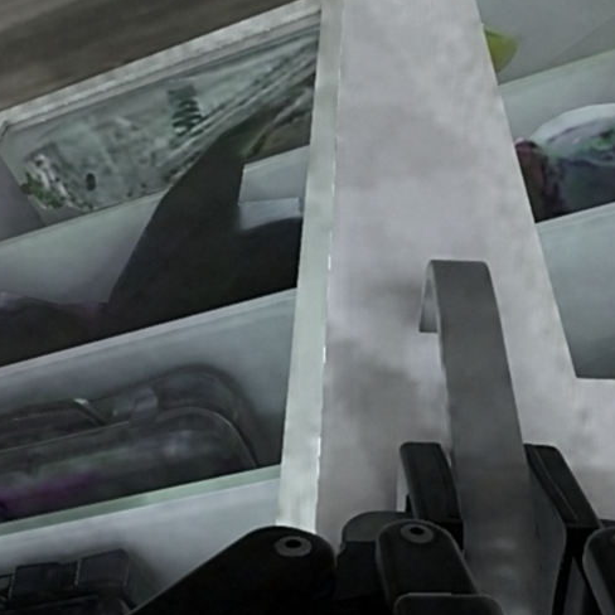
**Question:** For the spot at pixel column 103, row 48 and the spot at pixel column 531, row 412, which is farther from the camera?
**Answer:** That's the spot at pixel column 103, row 48.

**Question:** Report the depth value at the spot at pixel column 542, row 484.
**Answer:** 6 inches, roughly.

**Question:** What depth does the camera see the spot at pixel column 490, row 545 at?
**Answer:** 5 inches or so.

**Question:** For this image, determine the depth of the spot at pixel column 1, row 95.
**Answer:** The depth is 55 inches.

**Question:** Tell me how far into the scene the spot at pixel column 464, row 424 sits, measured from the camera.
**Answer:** It's roughly 6 inches from the lens.

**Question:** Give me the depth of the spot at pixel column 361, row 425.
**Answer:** Roughly 8 inches.

